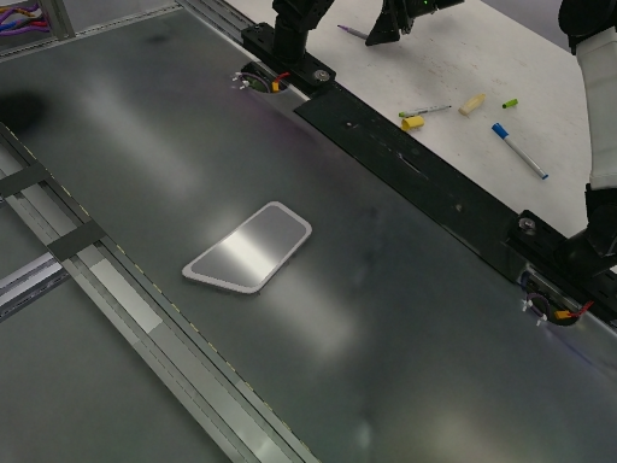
<question>Can you see whether the flat grey slab at x=277, y=234 or the white pen at x=530, y=162 is farther from the camera?</question>
<answer>the white pen</answer>
<question>If I'm looking through this camera, how far away is the highlighter pen at x=479, y=98 in meters? Round it.</question>
<answer>0.75 metres</answer>
<question>Given point x=526, y=259 and point x=170, y=46, return the one farther from the camera.</question>
<answer>point x=170, y=46</answer>
<question>Find the depth of point x=241, y=194. In meters, please. Round it.</question>
<answer>0.52 metres</answer>
<question>Looking from the camera, how much further away is point x=58, y=40 than point x=292, y=409 in meters? Round it.</question>
<answer>0.24 metres</answer>
<question>distance point x=241, y=194 and the highlighter pen at x=479, y=98
In meters, please. Round it.</question>
<answer>0.57 metres</answer>
<question>Guess how far point x=195, y=13 is from the lens. In meters, please. Round it.</question>
<answer>0.74 metres</answer>
